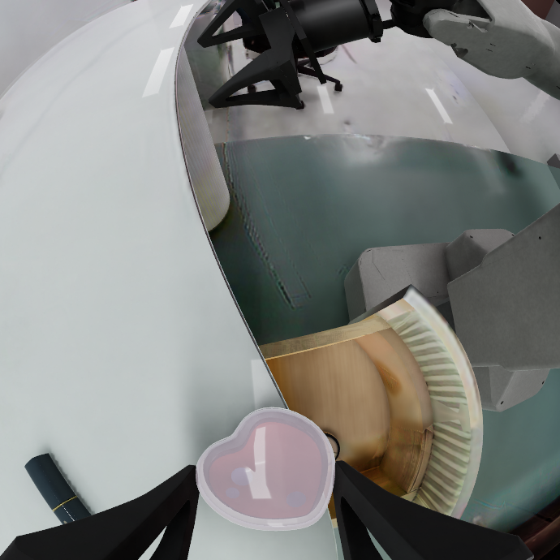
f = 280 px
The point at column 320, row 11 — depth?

145mm

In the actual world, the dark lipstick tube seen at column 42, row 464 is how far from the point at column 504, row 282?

534mm

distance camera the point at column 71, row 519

91mm

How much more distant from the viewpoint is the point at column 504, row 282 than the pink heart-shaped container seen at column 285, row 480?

226mm

